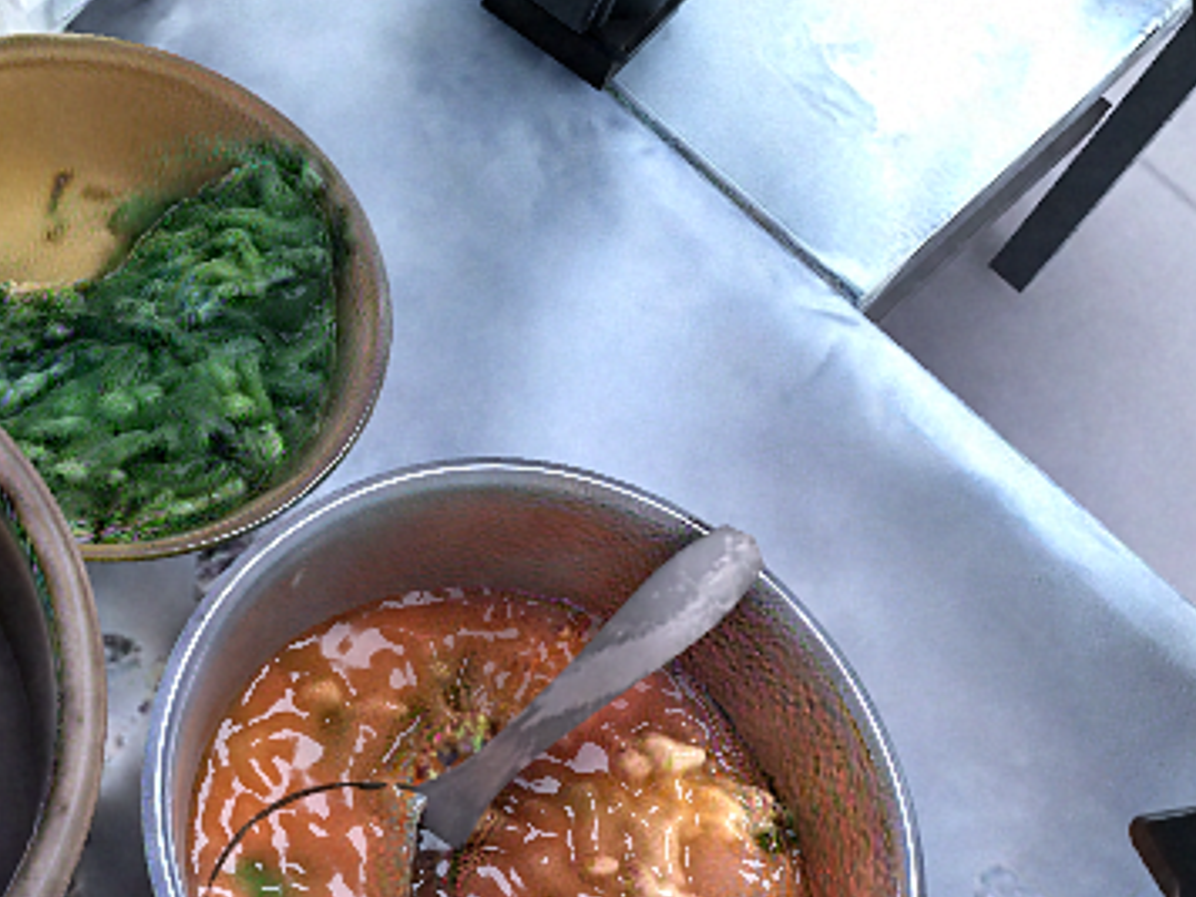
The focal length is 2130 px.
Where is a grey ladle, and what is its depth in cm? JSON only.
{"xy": [713, 569], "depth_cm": 65.2}
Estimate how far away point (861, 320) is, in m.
0.805
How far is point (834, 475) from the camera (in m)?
0.770
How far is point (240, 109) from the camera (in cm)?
69.9
